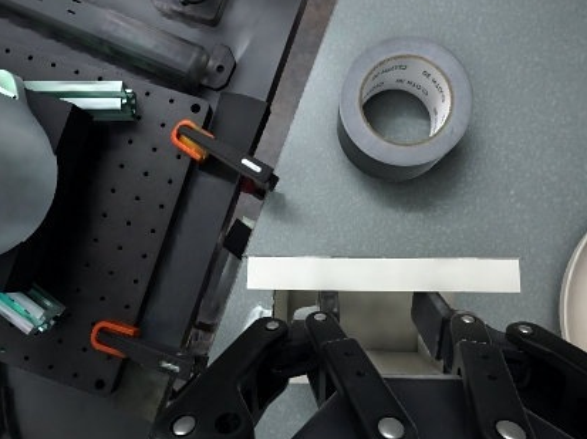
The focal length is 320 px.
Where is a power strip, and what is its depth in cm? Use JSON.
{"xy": [184, 63], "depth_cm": 30.8}
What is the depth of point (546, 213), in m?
0.32
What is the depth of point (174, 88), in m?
0.33
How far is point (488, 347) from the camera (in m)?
0.10
